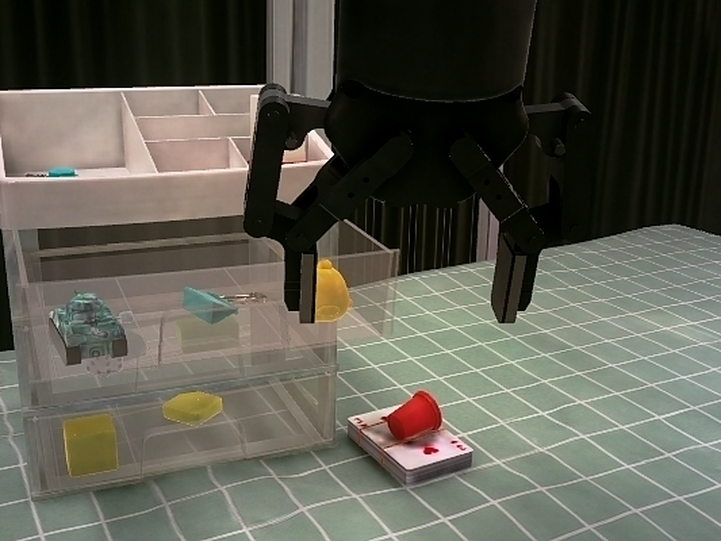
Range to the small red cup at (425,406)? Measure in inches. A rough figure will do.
Around 25 in
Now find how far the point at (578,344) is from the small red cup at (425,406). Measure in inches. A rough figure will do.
Around 10 in
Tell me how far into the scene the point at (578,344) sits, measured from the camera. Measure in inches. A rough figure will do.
Around 33 in
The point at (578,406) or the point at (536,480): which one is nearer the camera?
The point at (536,480)
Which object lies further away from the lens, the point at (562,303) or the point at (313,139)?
The point at (562,303)
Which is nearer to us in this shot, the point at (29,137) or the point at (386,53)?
The point at (386,53)
